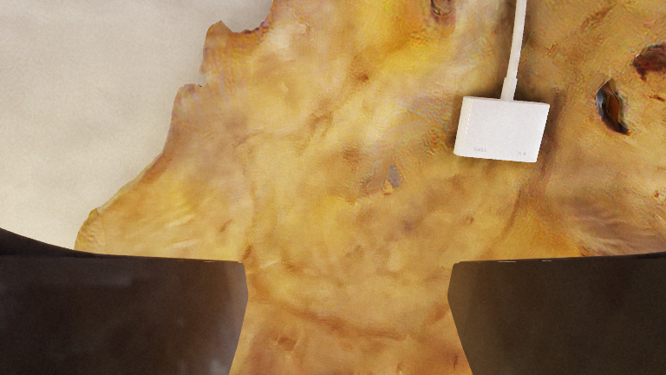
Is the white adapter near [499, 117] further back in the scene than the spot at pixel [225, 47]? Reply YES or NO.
YES
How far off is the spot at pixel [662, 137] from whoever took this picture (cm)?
18.8 centimetres or so.
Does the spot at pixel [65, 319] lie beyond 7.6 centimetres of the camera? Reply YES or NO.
NO
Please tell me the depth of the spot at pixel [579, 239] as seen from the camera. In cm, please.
19.0 centimetres.
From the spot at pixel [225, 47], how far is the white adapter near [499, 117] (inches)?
4.7 inches or so.
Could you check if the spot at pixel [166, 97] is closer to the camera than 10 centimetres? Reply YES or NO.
NO
